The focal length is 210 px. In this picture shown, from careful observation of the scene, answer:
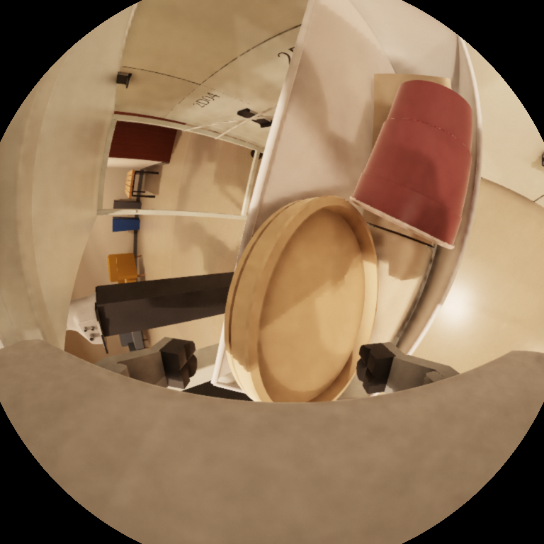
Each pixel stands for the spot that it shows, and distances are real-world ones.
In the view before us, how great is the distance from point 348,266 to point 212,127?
0.857 m

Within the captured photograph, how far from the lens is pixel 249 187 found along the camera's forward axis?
0.959 m

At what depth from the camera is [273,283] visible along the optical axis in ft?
0.329

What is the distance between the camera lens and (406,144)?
0.081 m

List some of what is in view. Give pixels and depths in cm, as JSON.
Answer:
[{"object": "locker door", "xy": [133, 83], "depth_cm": 28.2}, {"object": "red cup", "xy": [430, 153], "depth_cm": 7.4}, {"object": "round wooden lid", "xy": [317, 269], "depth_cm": 12.4}]

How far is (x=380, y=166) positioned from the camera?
9.9 centimetres

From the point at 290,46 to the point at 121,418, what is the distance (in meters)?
0.404

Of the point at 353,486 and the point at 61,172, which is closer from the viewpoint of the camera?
the point at 353,486

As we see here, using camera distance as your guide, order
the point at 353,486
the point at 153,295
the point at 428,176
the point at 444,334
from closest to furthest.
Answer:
the point at 353,486, the point at 428,176, the point at 444,334, the point at 153,295

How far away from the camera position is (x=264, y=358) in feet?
0.332

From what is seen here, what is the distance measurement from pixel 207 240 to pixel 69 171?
52.52 inches

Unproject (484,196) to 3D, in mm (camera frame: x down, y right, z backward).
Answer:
(-212, 597, -336)

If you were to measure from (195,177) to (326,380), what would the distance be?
184.1 cm

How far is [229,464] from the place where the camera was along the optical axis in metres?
0.021

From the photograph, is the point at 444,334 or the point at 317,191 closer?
the point at 317,191

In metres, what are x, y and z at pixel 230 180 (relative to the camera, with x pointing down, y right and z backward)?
(-0.565, -0.257, -1.190)

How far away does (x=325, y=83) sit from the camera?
95 millimetres

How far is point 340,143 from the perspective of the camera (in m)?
0.130
